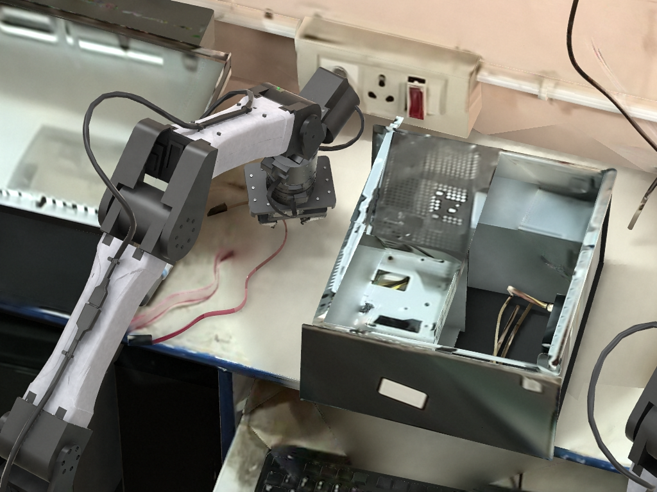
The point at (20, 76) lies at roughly 2.96 m from the camera.
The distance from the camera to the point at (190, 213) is 2.60 m.
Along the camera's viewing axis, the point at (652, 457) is 2.32 m out.
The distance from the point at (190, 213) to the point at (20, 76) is 0.45 m.
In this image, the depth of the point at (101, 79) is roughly 2.96 m.
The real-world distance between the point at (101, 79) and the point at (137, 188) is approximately 0.37 m.
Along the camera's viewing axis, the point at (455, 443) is 2.92 m out.
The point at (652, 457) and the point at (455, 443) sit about 0.62 m from each other.
